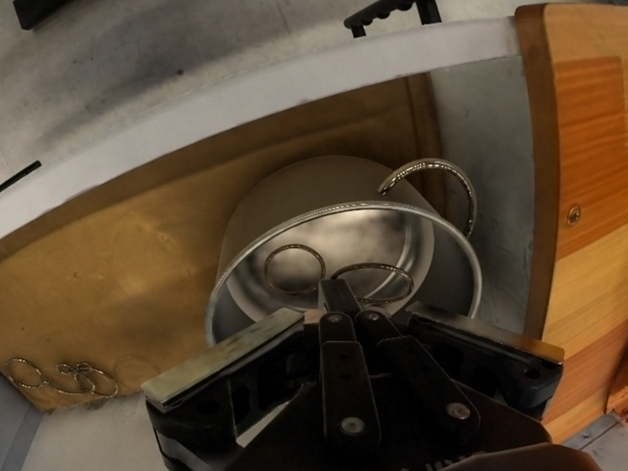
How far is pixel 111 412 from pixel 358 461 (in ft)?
0.73

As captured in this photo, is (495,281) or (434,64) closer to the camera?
(434,64)

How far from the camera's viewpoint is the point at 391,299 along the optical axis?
0.17m

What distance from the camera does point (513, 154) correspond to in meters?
0.11

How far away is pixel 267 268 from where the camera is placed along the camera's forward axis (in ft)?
0.62

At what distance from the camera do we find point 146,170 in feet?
0.48

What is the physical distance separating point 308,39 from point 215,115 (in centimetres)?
58.2

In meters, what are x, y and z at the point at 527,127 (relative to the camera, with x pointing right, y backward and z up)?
(0.067, -0.095, 0.034)

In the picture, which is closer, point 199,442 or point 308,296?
point 199,442

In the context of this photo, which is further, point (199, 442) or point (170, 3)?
point (170, 3)

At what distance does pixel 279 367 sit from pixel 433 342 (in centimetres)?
5.5

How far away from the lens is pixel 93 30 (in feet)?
1.56

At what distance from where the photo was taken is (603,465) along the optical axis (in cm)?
14.8

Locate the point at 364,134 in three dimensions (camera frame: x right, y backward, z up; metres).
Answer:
(0.023, -0.158, 0.046)

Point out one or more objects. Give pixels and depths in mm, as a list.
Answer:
- black bar handle (379, 9): 267 mm

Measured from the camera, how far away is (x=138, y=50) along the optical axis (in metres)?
0.51

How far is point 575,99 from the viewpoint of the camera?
0.08m

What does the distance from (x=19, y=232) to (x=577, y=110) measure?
0.782 feet
